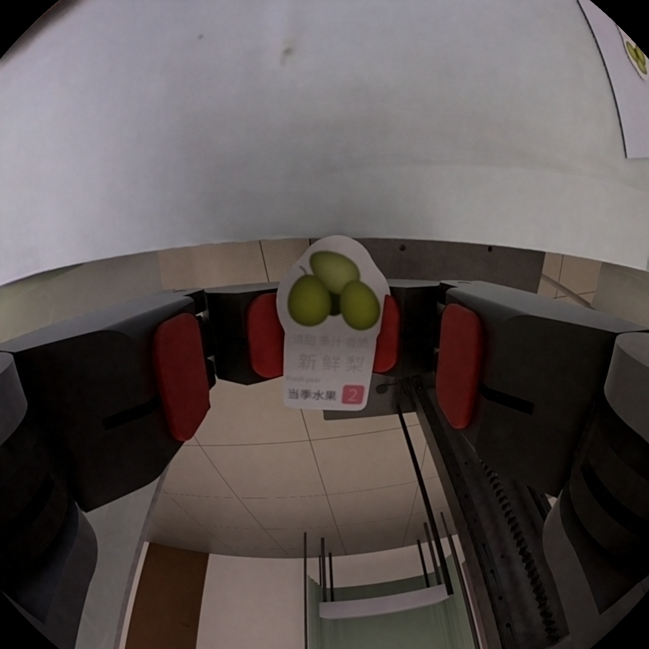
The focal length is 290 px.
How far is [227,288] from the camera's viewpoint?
12.2 cm

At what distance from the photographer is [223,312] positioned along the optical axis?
0.109 metres

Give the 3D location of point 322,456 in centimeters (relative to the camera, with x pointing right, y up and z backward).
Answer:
(-1.2, -68.7, -140.2)

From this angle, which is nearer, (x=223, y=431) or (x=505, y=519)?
(x=505, y=519)

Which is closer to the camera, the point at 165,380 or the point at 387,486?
the point at 165,380

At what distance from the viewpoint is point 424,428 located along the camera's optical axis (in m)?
0.488

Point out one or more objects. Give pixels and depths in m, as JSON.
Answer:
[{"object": "pear sticker", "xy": [320, 370], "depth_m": 0.119}]

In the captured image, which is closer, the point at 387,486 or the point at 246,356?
the point at 246,356

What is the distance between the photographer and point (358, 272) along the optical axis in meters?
0.106

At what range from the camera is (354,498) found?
166.2cm

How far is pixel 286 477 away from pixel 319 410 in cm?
60.9

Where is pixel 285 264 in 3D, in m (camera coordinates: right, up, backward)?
(-0.125, 0.194, -0.913)

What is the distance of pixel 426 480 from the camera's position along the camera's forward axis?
5.282 ft

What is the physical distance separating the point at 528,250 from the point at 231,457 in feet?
5.168

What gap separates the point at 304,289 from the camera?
0.107 metres

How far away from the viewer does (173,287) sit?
0.931 meters

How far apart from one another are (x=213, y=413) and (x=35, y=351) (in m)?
1.349

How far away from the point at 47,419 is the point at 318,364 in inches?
3.82
